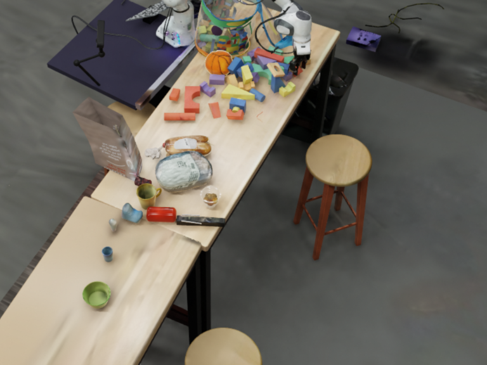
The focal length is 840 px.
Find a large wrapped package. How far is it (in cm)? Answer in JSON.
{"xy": [192, 176], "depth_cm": 374.3}
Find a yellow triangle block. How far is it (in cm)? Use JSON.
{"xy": [229, 94], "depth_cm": 411.3}
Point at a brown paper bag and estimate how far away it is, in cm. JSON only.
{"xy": [106, 124], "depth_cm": 382.3}
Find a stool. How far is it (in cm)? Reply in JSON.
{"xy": [330, 161], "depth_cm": 429.1}
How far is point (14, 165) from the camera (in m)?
5.27
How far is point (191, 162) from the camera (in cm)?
377.3
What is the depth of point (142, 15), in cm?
460.6
